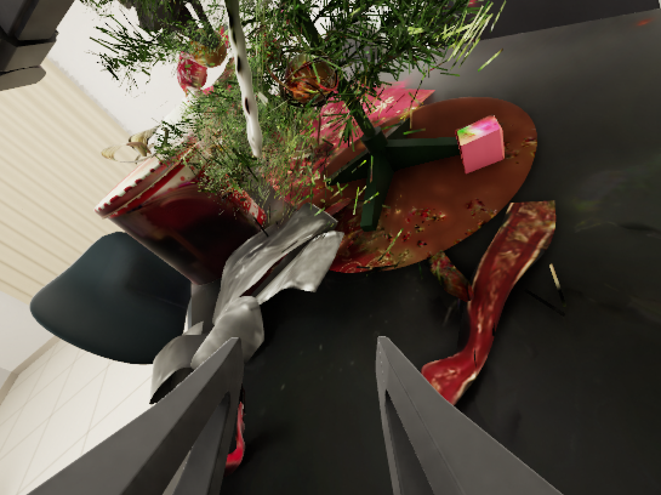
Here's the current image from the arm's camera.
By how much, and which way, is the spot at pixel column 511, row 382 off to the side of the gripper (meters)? 0.107 meters right, approximately.
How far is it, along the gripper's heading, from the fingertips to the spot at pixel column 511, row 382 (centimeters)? 4.5 centimeters ahead.
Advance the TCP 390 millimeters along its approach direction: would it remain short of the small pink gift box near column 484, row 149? No.
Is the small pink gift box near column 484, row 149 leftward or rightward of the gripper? It's right for the small pink gift box near column 484, row 149.
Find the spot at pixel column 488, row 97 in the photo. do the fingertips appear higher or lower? The fingertips are lower in the photo.
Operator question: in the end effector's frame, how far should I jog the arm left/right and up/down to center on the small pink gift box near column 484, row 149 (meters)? In gripper coordinates, pointing the fingers straight at the small pink gift box near column 484, row 149 calls for a shift of 0.151 meters right and 0.031 meters up.
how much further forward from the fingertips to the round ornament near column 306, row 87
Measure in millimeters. It's 103 millimeters.
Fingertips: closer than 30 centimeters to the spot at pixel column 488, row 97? No.
